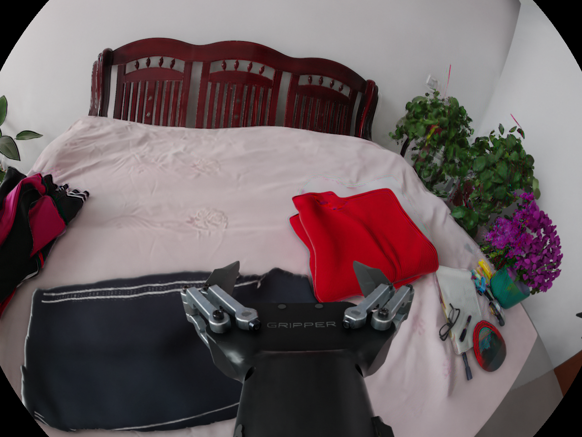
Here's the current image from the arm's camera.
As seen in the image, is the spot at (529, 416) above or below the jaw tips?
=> Below
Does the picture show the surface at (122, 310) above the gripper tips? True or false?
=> False
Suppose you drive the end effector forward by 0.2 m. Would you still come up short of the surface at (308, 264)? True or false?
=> True
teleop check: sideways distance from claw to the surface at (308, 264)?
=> Right: 0.035 m
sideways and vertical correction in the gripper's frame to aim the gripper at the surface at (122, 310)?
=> Left: 0.307 m, down: 0.143 m
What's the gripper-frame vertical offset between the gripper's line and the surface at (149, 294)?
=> Down: 0.130 m
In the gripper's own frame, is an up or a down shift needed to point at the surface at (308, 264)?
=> Down
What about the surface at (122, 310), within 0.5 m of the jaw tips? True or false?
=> True
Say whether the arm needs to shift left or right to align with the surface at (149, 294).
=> Left
